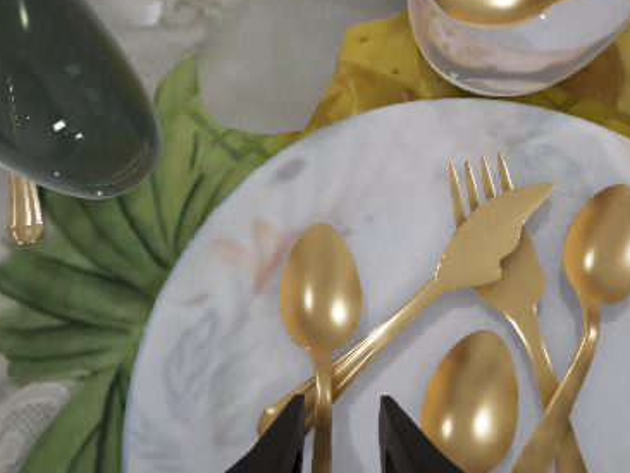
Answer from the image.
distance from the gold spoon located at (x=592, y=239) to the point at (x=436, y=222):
3 inches
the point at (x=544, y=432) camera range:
4 inches
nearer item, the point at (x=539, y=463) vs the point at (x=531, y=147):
The point at (x=539, y=463)
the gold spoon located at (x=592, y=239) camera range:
6 inches
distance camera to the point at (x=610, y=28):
6 inches
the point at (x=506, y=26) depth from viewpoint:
7 inches
